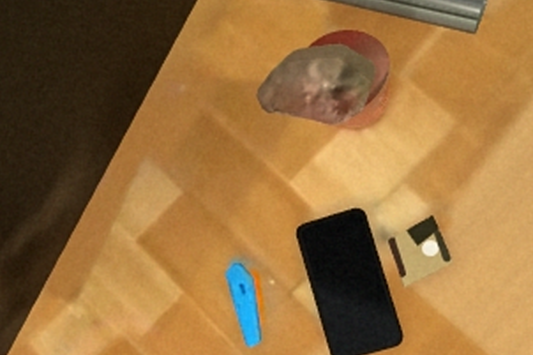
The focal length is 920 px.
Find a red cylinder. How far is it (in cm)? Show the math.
Location: (315, 73)
Edge pixels: (270, 71), (389, 81)
Span in pixels = sqrt((389 - 270)^2 + (81 - 71)^2) = 119 px
True span ≈ 11.3 cm
Distance from the camera = focal length * true span / span in pixels = 920 * 11.3 / 119 = 87.4 cm
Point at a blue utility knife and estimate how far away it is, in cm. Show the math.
Location: (240, 287)
Edge pixels: (235, 263), (258, 342)
Span in pixels = sqrt((258 - 235)^2 + (342 - 263)^2) = 82 px
True span ≈ 8.9 cm
Distance from the camera = focal length * true span / span in pixels = 920 * 8.9 / 82 = 99.9 cm
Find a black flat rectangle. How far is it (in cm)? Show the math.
Location: (350, 295)
Edge pixels: (328, 215), (369, 354)
Span in pixels = sqrt((369 - 328)^2 + (354 - 215)^2) = 145 px
True span ≈ 15.3 cm
Distance from the camera = focal length * true span / span in pixels = 920 * 15.3 / 145 = 97.1 cm
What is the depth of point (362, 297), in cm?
94.8
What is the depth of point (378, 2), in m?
0.961
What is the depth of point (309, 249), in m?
0.970
